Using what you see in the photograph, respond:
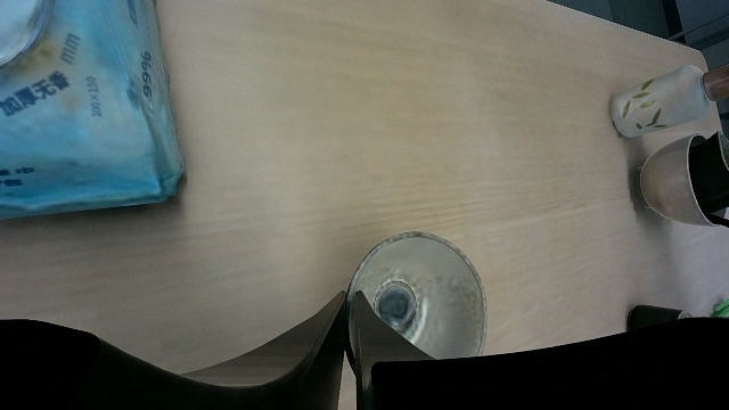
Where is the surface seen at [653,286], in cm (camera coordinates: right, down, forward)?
(39.1, 11.0, 36.8)

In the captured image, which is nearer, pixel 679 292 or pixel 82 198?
pixel 82 198

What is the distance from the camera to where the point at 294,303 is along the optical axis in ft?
0.573

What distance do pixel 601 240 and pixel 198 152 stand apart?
42.8 cm

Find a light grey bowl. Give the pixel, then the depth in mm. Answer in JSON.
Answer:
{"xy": [672, 197], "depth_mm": 328}

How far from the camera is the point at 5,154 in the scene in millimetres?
94

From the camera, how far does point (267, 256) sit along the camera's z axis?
17.1cm

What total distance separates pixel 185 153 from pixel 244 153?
0.032 m

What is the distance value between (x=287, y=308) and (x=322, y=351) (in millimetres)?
123

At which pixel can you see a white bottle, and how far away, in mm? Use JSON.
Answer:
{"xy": [662, 108], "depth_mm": 330}

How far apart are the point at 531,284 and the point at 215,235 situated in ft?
0.924

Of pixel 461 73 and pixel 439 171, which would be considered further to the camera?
pixel 461 73

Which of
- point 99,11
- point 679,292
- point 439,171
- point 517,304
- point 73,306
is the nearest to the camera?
point 99,11

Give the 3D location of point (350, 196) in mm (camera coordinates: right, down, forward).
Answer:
(-10, -6, 199)

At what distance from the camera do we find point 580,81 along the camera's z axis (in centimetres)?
35.2

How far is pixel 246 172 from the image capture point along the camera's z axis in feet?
0.564

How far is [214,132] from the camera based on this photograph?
0.167 metres

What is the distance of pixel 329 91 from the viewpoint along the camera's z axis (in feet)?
0.664

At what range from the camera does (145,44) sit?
130 mm
